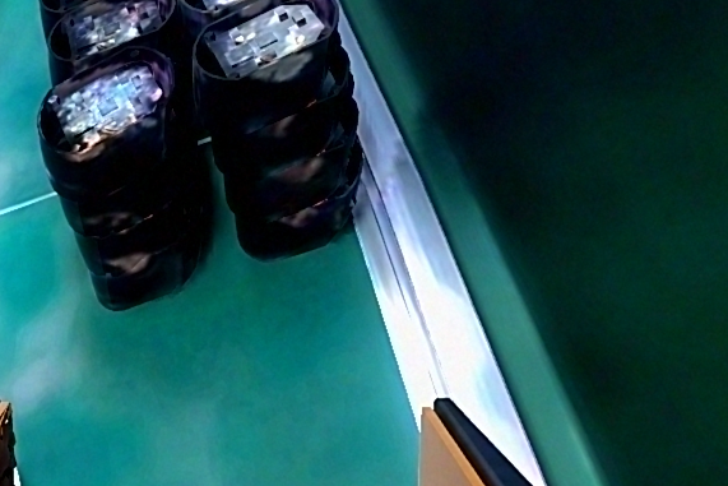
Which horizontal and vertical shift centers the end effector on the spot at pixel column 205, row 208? left 8 mm, up 3 mm
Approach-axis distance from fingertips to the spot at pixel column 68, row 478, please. 311 mm
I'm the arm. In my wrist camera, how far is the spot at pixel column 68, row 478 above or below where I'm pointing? down 131 mm
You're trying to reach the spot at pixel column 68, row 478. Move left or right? left
